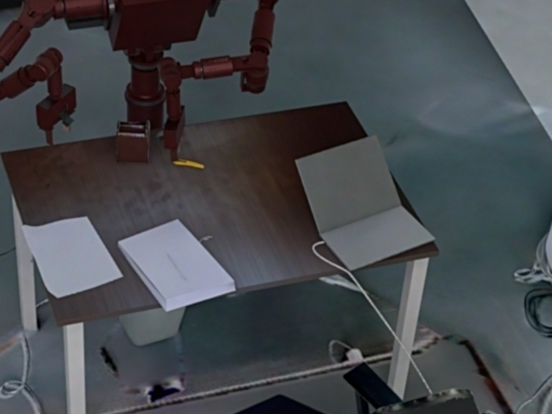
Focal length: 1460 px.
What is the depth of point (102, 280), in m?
4.34
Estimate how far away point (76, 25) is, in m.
4.60
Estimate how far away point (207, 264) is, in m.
4.39
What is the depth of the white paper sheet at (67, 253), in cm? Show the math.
Physical size ~ 21.5 cm
Endpoints: (38, 266), (100, 239)
Apparent size = sqrt((100 - 38)**2 + (266 - 239)**2) = 68 px
Depth = focal length * physical size / apparent size = 1460 * 21.5 / 68 = 461.6 cm
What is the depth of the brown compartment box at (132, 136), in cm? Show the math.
Physical size ~ 13.4 cm
Endpoints: (132, 122), (132, 162)
Apparent size = 162 - 122 = 40 px
Depth = focal length * physical size / apparent size = 1460 * 13.4 / 40 = 489.1 cm
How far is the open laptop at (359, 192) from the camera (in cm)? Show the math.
Physical size ~ 38.5 cm
Endpoints: (342, 144), (384, 258)
Apparent size = sqrt((384 - 342)**2 + (258 - 144)**2) = 121 px
Depth = focal length * physical size / apparent size = 1460 * 38.5 / 121 = 464.5 cm
